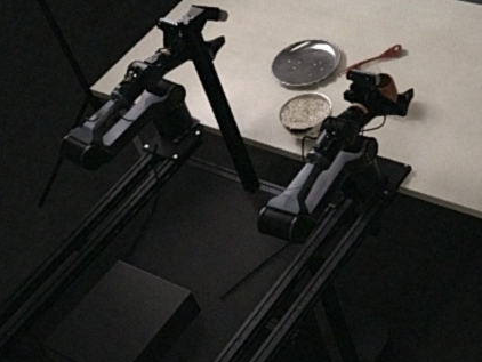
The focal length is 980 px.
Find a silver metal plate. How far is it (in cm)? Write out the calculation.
Pixel: (306, 62)
Endpoints: (272, 73), (340, 51)
Apparent span = sqrt((340 - 272)^2 + (73 - 51)^2) = 71 px
True span: about 19.8 cm
Distance from the camera = focal length * true span / apparent span = 980 * 19.8 / 71 = 273.3 cm
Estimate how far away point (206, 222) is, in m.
2.397
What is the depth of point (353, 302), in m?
3.063
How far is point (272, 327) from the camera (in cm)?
214.0
